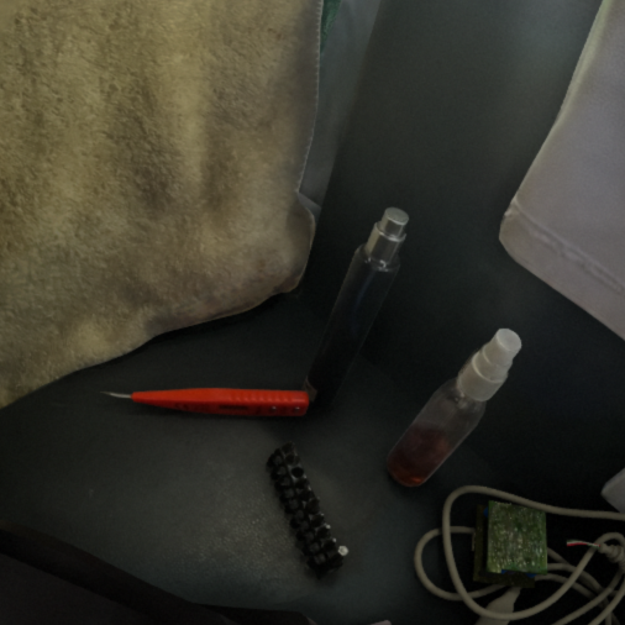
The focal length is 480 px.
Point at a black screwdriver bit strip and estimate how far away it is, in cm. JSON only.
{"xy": [300, 505], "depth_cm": 26.0}
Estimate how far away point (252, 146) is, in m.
0.30
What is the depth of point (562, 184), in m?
0.19
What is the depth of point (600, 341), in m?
0.24
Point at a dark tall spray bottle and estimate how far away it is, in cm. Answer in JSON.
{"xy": [346, 332], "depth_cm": 27.7}
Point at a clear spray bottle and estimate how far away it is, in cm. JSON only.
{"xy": [406, 460], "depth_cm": 28.1}
